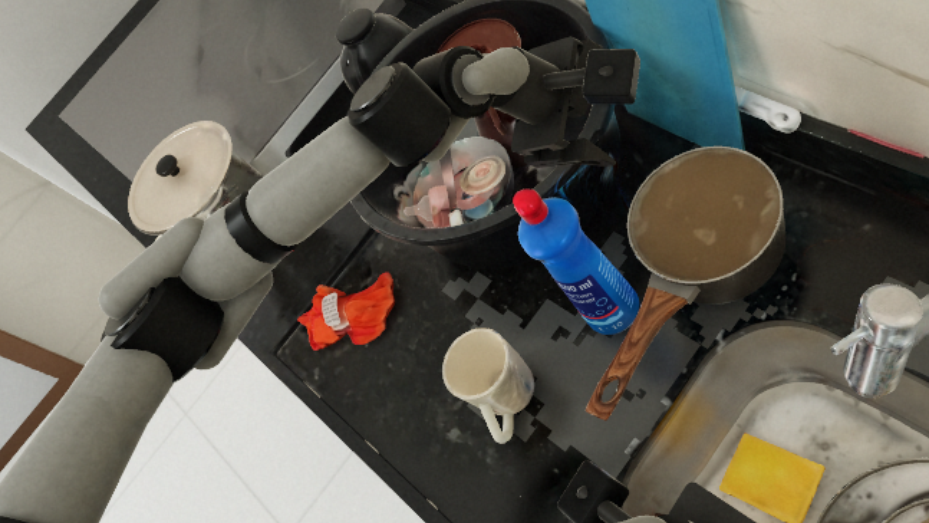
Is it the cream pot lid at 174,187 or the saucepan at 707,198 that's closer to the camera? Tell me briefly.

The saucepan, it seems.

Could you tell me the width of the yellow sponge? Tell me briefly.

Approximately 10.3 cm.

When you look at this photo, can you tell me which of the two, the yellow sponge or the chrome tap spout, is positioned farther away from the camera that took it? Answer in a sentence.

That would be the yellow sponge.

